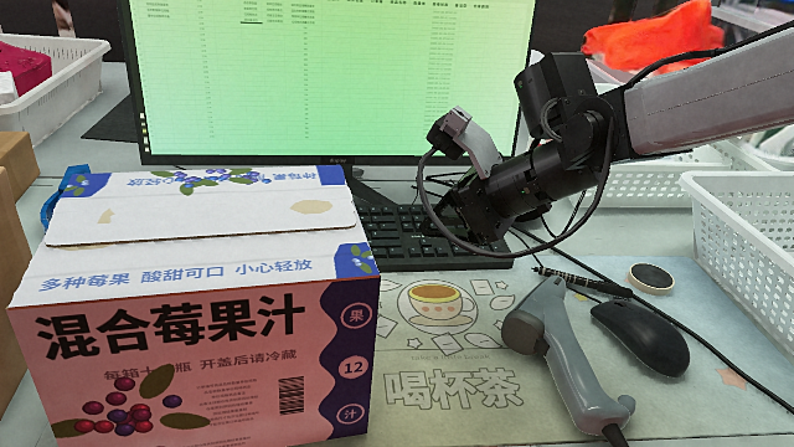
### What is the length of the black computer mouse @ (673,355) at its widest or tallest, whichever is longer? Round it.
Somewhere around 11 cm.

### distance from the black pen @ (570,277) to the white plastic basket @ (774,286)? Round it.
They're about 24 cm apart.

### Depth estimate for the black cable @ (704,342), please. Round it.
It's roughly 66 cm from the lens.

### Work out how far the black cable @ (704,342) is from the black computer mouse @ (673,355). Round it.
The distance is about 9 cm.

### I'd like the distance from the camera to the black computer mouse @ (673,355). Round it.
Estimated at 60 cm.

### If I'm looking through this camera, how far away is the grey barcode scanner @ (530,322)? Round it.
Around 59 cm.

